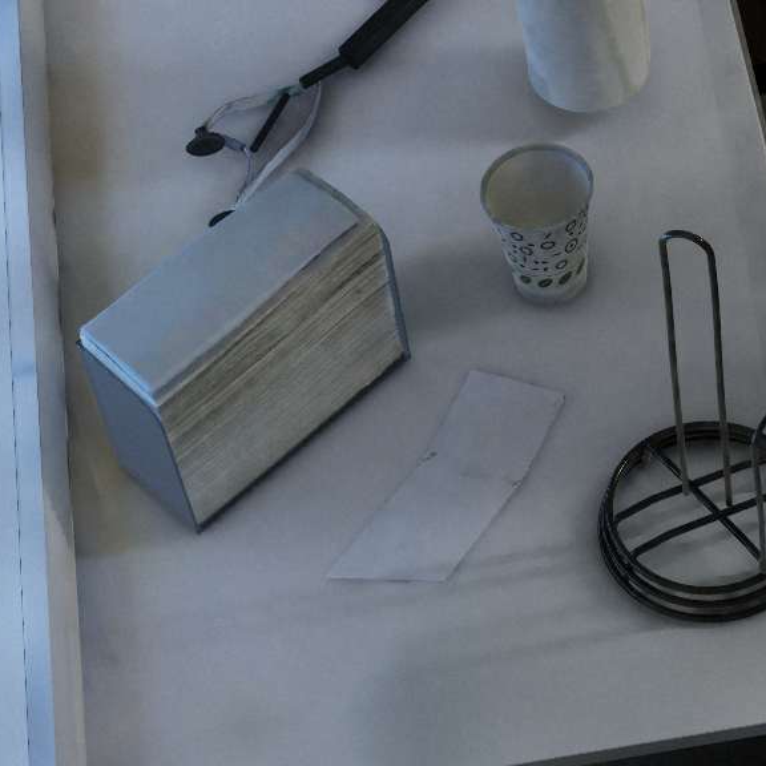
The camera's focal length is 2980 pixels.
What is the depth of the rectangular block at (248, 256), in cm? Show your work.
Actual span ≈ 20.9 cm
Edges: (115, 362), (327, 194)
Apparent span = √((327 - 115)² + (362 - 194)²) = 270 px
Distance = focal length · actual span / apparent span = 2980 · 20.9 / 270 = 230.7 cm
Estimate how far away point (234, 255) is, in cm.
222.8
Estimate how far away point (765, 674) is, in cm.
216.2
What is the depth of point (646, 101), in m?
2.500
